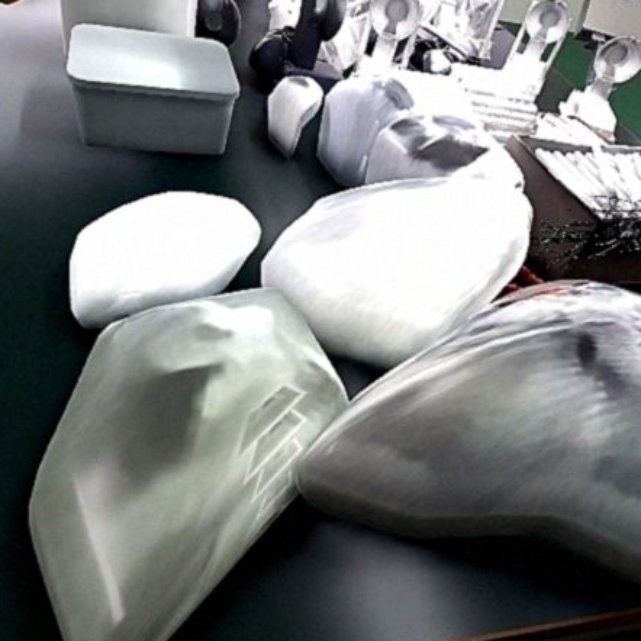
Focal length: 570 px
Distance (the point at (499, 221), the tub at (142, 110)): 451mm.
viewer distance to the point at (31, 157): 681mm.
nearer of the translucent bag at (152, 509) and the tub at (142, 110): The translucent bag.
